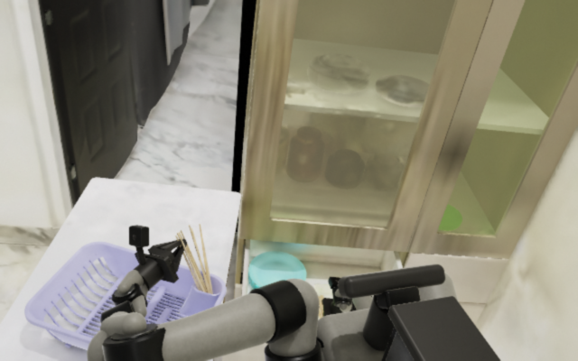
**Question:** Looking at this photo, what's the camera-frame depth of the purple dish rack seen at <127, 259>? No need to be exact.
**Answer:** Approximately 127 cm.

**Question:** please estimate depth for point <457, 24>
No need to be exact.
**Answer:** Approximately 131 cm.

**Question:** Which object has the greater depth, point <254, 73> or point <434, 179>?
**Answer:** Point <434, 179>.

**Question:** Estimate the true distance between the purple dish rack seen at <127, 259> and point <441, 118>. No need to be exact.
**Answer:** Approximately 97 cm.

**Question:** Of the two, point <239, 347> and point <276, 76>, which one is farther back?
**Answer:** Point <276, 76>.

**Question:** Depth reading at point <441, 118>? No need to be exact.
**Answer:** Approximately 146 cm.

